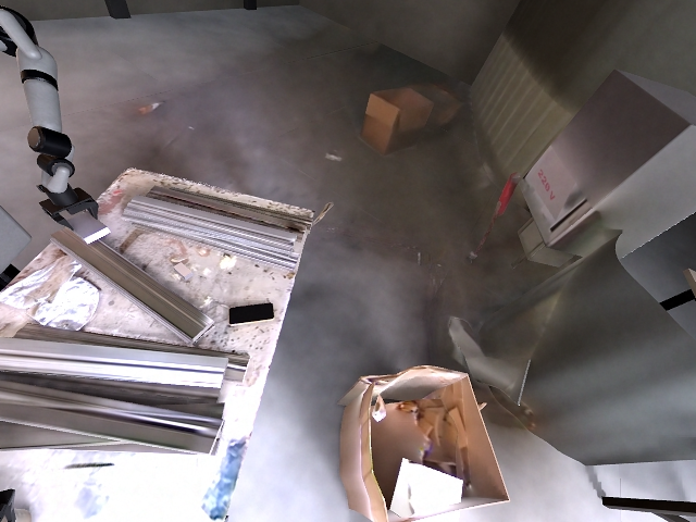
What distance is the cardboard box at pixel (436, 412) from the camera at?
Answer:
Approximately 130.4 centimeters
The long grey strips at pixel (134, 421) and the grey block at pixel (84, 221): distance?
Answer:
Approximately 63.6 centimeters
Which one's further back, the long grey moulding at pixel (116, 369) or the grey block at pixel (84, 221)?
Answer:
The grey block
